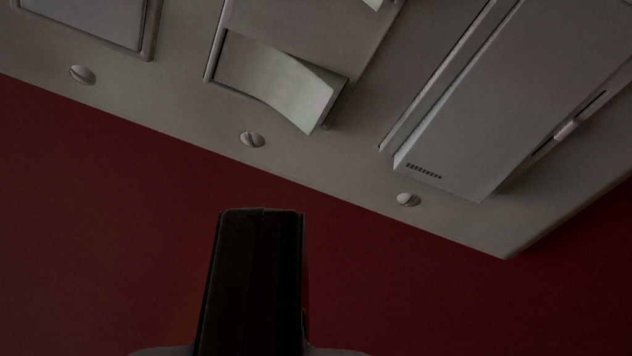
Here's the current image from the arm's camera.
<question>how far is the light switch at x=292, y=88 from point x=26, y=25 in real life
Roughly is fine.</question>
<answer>0.06 m</answer>
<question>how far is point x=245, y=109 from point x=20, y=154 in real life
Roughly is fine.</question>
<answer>0.10 m</answer>
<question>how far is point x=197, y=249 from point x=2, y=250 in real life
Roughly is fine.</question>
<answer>0.10 m</answer>
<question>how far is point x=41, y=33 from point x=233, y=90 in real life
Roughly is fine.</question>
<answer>0.05 m</answer>
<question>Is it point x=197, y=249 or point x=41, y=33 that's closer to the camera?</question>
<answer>point x=41, y=33</answer>
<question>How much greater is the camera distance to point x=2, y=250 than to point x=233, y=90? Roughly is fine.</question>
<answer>0.13 m</answer>
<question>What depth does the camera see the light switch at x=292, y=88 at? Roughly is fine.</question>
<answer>0.15 m</answer>
